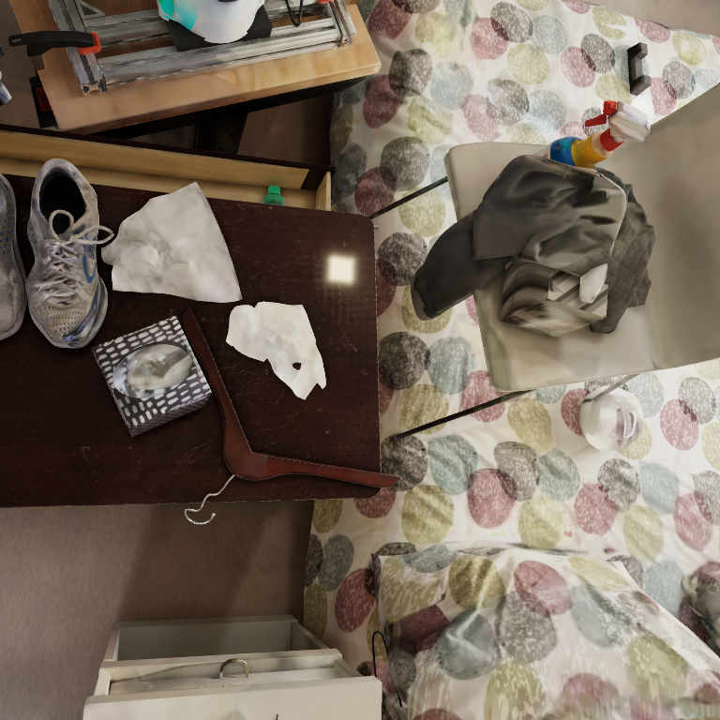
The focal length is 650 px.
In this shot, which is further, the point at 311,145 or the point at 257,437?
the point at 311,145

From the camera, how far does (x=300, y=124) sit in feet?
6.636

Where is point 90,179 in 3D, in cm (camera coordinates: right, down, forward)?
(-47.1, -31.5, 114.0)

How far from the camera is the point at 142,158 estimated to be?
3.683 ft

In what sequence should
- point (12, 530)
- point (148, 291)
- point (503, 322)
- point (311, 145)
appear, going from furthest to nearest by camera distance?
point (311, 145)
point (12, 530)
point (503, 322)
point (148, 291)

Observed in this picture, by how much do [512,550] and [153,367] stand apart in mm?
937

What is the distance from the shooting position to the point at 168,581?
165.6 cm

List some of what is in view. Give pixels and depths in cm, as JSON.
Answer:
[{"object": "wooden coat hanger", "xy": [236, 443], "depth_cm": 98.3}, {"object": "patterned tissue box", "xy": [148, 394], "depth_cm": 86.2}, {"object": "white tissue", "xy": [150, 253], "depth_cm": 98.1}, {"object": "grey running shoe", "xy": [68, 238], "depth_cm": 88.7}, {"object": "dark grey cloth garment", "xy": [541, 192], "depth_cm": 99.2}]

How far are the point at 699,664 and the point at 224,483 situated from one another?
99.6cm

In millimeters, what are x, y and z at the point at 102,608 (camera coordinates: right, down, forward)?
(-630, 609, 1599)

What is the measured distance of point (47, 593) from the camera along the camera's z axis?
1.568 metres

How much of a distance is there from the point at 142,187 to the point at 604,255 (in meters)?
0.792

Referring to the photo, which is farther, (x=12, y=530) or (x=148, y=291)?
(x=12, y=530)

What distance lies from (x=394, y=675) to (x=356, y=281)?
0.746m

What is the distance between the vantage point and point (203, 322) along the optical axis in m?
1.016

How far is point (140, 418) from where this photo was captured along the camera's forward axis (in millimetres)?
836

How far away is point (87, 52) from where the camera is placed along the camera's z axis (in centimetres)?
105.9

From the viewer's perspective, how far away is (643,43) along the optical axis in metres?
1.864
